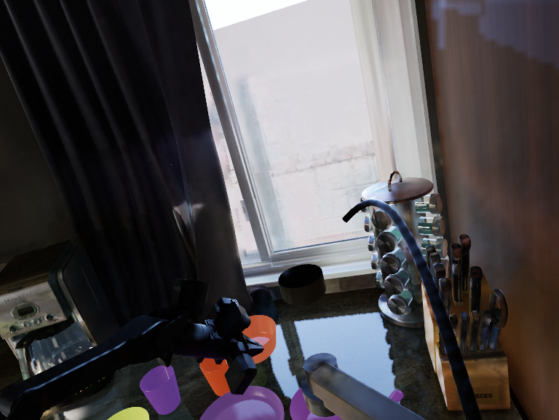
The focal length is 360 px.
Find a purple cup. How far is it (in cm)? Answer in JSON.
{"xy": [164, 386], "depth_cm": 79.1}
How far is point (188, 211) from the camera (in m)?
1.041
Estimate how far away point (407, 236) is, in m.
0.228
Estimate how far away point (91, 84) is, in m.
0.943
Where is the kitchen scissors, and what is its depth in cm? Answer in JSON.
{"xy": [491, 305], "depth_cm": 54.6}
